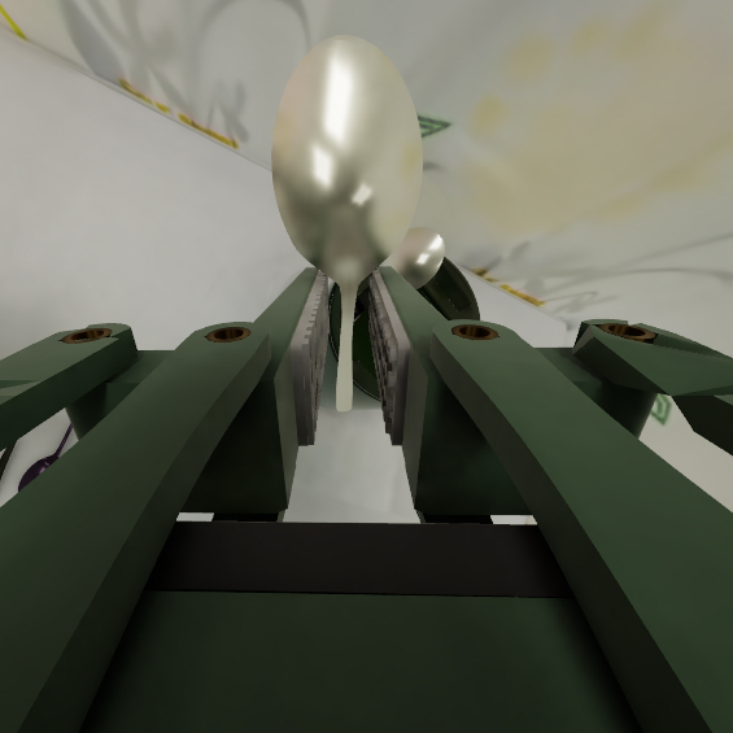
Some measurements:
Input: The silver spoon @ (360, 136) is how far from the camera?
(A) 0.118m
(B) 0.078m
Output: B
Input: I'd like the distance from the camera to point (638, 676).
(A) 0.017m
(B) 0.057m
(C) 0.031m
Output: A
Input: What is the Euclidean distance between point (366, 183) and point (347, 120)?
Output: 0.013m
